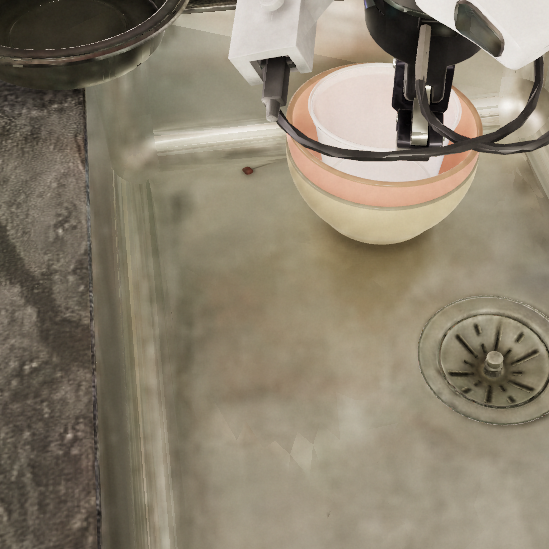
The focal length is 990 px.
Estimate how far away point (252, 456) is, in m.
0.661
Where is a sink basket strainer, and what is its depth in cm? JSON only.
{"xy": [480, 350], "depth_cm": 75.9}
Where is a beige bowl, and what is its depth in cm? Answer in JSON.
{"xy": [382, 226], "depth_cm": 74.1}
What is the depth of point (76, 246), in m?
0.591
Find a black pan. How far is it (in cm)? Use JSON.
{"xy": [96, 32], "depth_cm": 73.7}
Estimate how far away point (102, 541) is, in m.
0.465
